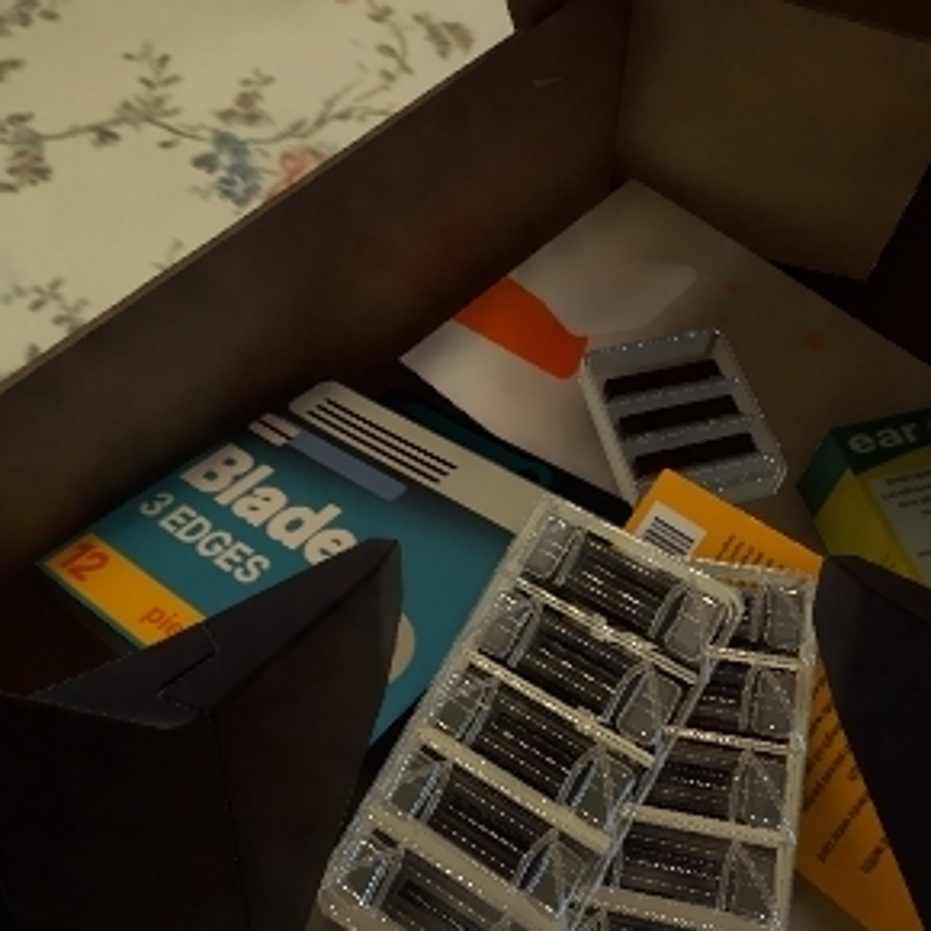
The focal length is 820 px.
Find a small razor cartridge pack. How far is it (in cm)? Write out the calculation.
Position in the image: (688, 428)
Opposite edges: (603, 451), (753, 395)
Size in the image = sqrt((753 - 603)^2 + (451 - 395)^2) = 160 px
Actual size ≈ 4.6 cm
Distance = focal length * actual size / size in the image = 820 * 4.6 / 160 = 23.6 cm
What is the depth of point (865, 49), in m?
0.214
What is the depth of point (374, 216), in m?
0.192
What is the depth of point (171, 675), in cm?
6.5
